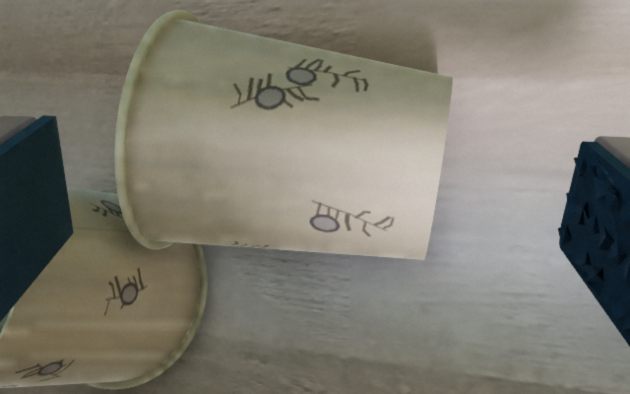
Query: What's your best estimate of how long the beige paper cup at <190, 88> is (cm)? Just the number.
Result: 8.3
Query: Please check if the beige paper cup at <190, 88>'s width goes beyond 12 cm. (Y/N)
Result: N
